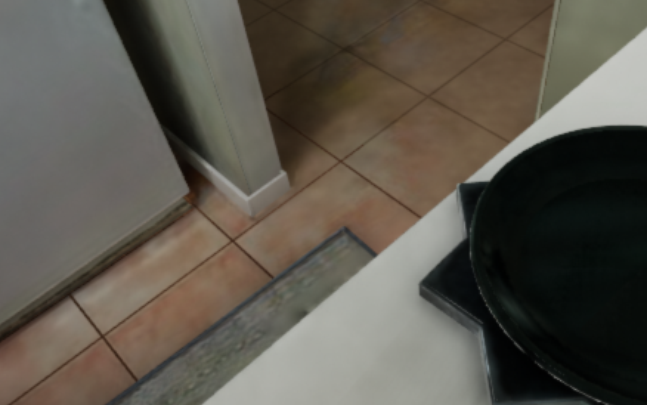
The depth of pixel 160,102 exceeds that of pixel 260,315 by 0.31 m.
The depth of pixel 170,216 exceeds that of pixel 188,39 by 0.33 m.
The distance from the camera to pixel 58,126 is 1.23 m.
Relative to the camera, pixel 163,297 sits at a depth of 1.40 m.
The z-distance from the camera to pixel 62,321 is 1.39 m.
